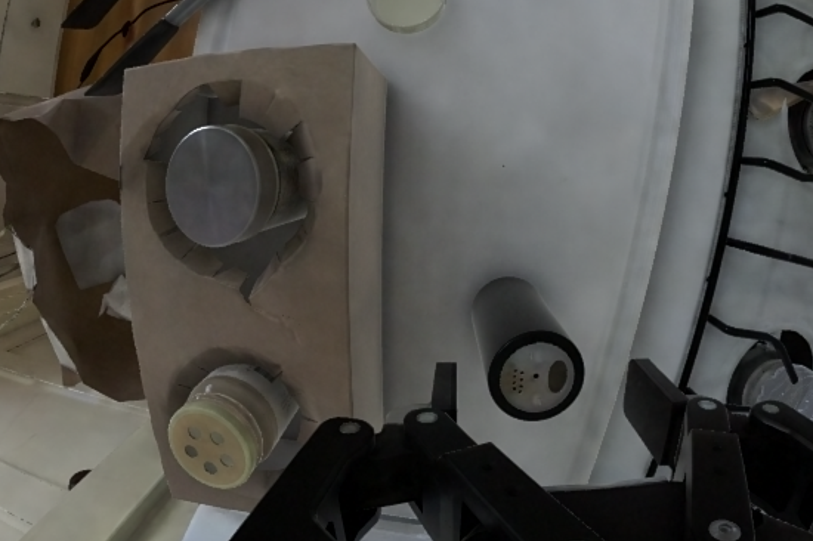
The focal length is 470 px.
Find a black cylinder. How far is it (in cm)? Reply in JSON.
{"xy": [531, 365], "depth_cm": 17.3}
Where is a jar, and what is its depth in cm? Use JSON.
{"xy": [278, 408], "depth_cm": 19.4}
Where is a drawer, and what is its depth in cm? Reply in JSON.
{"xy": [18, 40], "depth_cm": 82.6}
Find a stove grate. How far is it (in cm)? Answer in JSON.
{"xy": [803, 178], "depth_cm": 25.5}
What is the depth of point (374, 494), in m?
0.10
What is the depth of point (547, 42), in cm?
22.5
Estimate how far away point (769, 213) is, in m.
0.31
